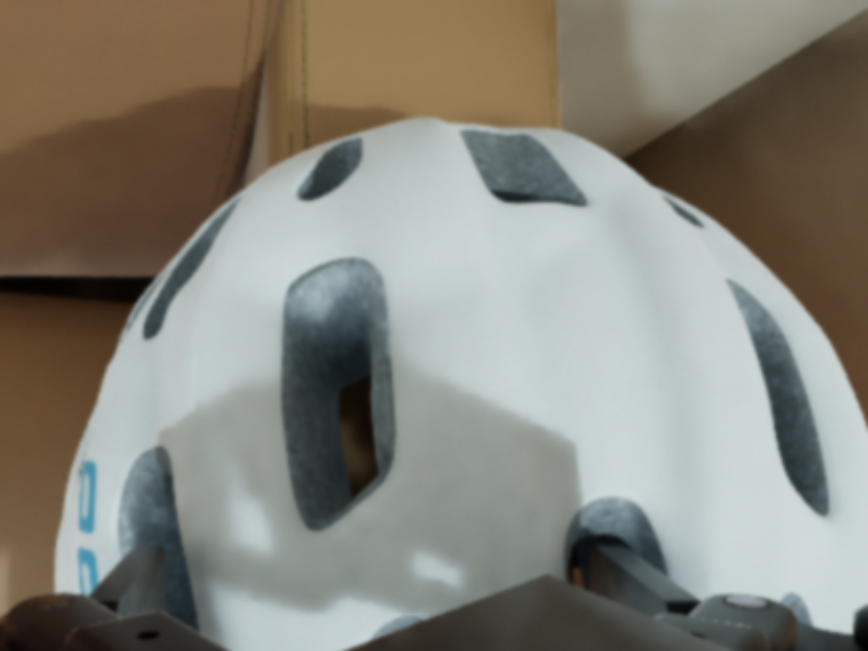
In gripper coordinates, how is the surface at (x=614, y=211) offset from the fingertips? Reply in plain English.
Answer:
Head 5.3cm right, 7.8cm up and 1.8cm forward.
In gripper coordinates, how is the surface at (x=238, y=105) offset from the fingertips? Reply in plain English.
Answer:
Head 4.4cm left, 13.7cm up and 14.0cm forward.
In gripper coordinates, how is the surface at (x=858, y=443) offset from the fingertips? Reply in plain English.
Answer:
Head 10.7cm right, 2.6cm up and 1.6cm forward.
